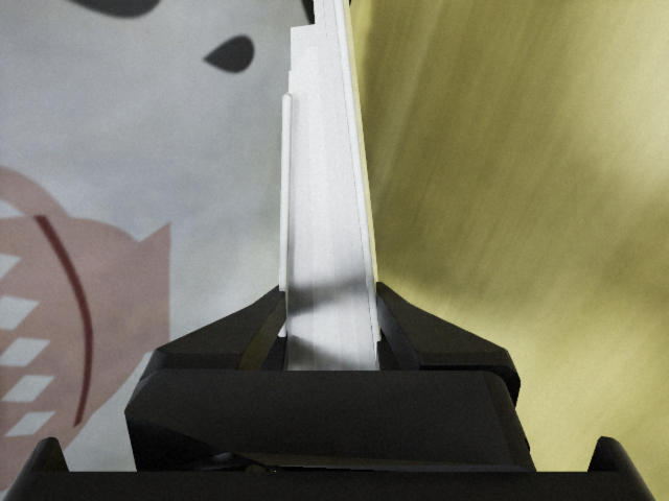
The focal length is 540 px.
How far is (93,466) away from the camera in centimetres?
43.3

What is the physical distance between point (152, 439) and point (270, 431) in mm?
22

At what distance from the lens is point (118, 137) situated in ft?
0.899

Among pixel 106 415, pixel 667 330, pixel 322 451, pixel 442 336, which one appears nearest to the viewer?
pixel 322 451

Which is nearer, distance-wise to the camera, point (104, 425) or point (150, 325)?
point (150, 325)

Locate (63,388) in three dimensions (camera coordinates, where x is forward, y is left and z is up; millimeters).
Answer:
(352, 177, -91)

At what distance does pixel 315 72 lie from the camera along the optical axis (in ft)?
0.466

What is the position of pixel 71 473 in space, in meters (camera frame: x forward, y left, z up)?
(0.083, 0.041, -0.035)

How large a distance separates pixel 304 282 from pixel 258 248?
25.7cm

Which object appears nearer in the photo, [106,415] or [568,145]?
[568,145]

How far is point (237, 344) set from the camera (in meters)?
0.111

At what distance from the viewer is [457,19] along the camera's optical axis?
269mm

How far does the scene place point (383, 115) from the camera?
33.0cm

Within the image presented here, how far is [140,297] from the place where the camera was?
13.99 inches

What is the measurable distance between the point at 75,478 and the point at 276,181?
12.31 inches

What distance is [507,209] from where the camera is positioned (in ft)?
0.894

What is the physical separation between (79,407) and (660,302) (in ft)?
1.174
